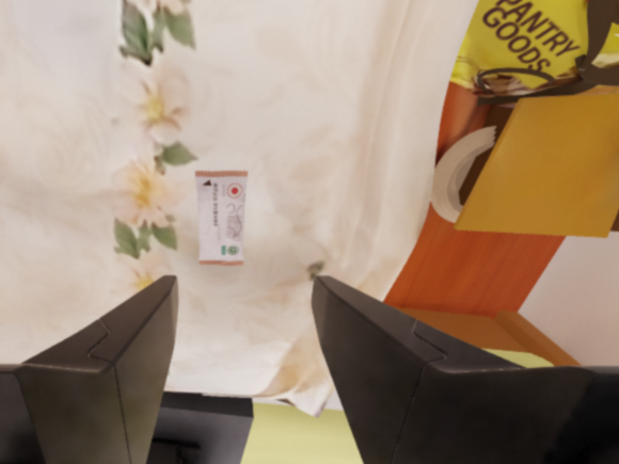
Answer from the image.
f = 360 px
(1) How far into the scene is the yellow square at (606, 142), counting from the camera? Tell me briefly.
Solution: The camera is 891 mm from the yellow square at (606, 142).
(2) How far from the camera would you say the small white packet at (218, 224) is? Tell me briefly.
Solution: I'd estimate 192 mm.
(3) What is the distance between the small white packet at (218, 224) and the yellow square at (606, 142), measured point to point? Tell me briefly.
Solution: roughly 914 mm
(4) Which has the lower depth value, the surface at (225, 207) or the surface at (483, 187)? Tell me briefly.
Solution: The surface at (225, 207), I think.
